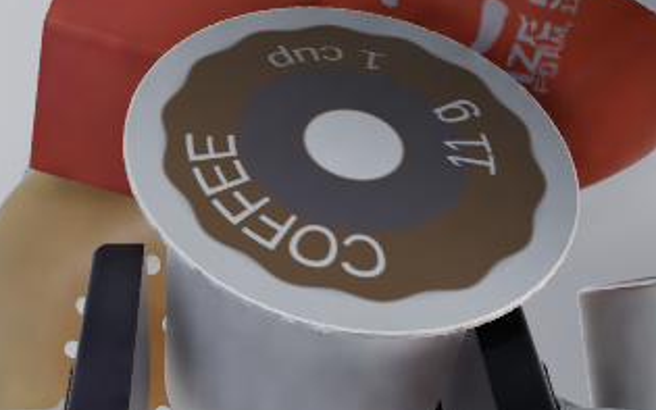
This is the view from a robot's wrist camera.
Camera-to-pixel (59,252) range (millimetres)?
189

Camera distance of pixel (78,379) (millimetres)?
118

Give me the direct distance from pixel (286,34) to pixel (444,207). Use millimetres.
32

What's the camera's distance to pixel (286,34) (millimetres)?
142

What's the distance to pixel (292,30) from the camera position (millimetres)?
143

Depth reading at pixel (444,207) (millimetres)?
126

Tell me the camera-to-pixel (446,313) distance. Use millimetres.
116

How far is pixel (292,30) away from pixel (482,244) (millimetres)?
38

